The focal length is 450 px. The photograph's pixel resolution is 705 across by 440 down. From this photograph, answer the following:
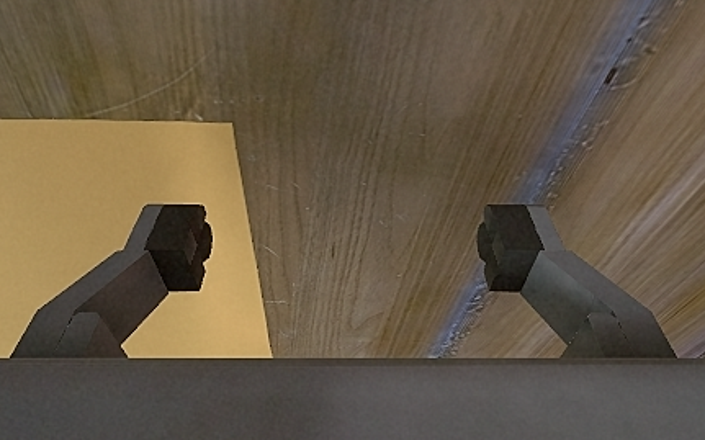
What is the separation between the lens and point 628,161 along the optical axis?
0.29 meters

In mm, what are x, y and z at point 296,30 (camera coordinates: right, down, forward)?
(-28, -98, 216)

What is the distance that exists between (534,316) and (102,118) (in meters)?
0.39

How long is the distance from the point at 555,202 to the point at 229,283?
0.860 ft

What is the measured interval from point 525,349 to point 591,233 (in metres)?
0.18

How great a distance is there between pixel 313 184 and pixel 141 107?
114 millimetres

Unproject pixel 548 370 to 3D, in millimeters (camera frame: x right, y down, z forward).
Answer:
(33, 25, 79)

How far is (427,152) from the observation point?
27.8 cm

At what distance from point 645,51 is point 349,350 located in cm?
36.7

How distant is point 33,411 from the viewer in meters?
0.07

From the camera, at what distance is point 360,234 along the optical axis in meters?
0.34

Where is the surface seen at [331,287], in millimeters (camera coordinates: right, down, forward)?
(-18, 54, 388)

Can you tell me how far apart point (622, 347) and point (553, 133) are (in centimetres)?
20.8

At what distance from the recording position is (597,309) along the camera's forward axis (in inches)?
3.88

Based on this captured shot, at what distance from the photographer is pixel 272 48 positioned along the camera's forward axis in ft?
0.73

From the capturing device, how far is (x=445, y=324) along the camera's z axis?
1.440ft

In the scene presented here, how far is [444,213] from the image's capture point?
321 millimetres

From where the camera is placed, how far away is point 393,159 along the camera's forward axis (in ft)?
0.93
